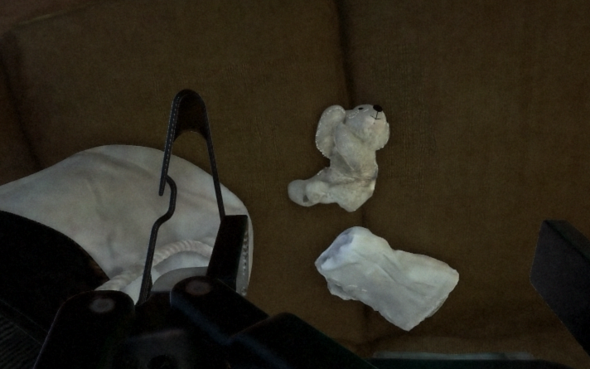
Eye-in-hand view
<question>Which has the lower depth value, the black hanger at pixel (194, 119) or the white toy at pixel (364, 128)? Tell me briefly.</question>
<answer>Should be the black hanger.</answer>
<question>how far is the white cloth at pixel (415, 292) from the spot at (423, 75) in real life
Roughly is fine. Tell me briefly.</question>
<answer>Close to 32cm.</answer>
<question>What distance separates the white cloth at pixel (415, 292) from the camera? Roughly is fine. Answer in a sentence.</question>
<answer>It's roughly 82cm from the lens.</answer>
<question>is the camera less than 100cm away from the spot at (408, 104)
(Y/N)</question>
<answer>Y.</answer>
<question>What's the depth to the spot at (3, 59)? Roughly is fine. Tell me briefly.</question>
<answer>Around 87cm.</answer>
